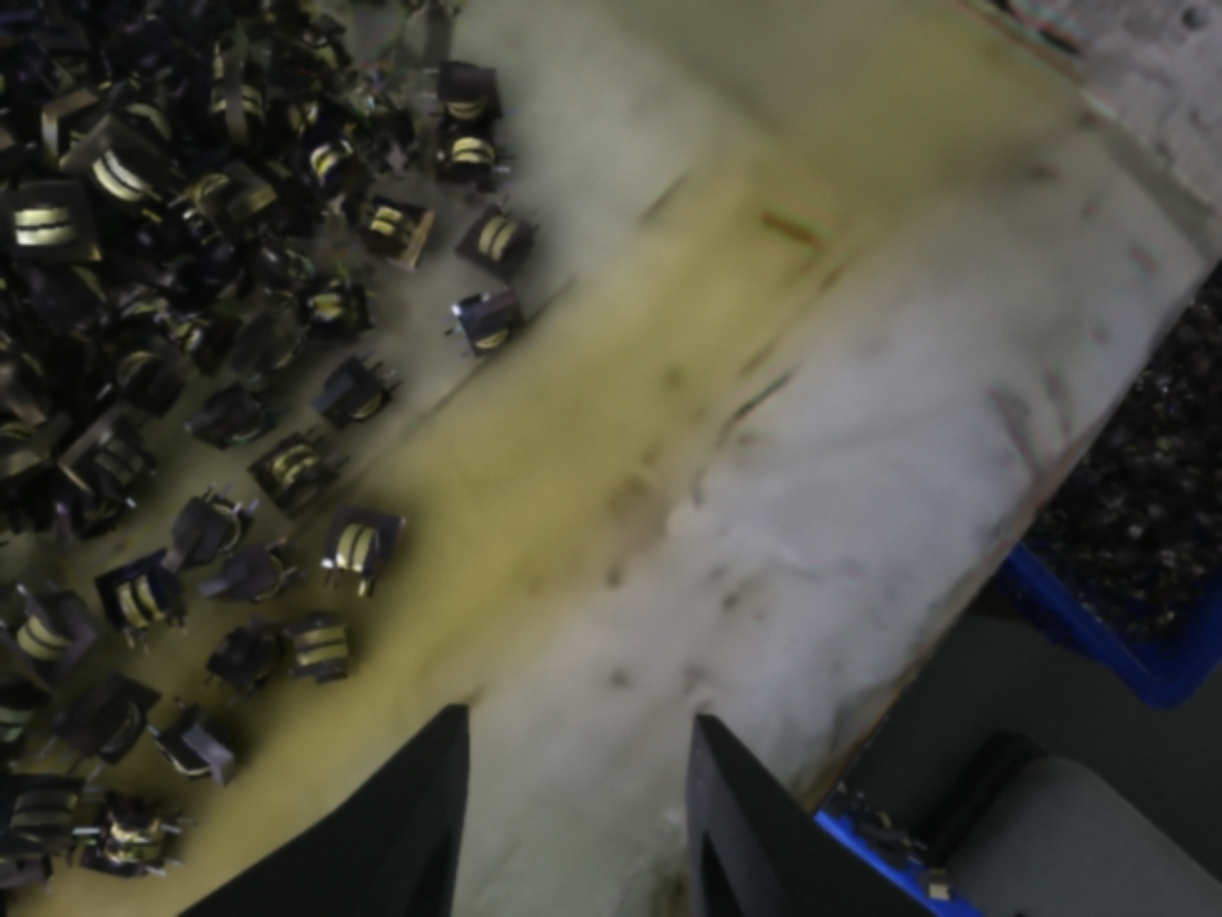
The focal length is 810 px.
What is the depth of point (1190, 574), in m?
0.474
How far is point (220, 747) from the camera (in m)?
0.164
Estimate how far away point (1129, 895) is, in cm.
65.9
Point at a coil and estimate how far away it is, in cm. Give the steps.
Pixel: (484, 329)
Edges: (471, 296), (497, 349)
Apparent size = sqrt((497 - 471)**2 + (349 - 296)**2) = 59 px
True size ~ 1.4 cm
Distance = focal length * true size / apparent size = 810 * 1.4 / 59 = 19.2 cm
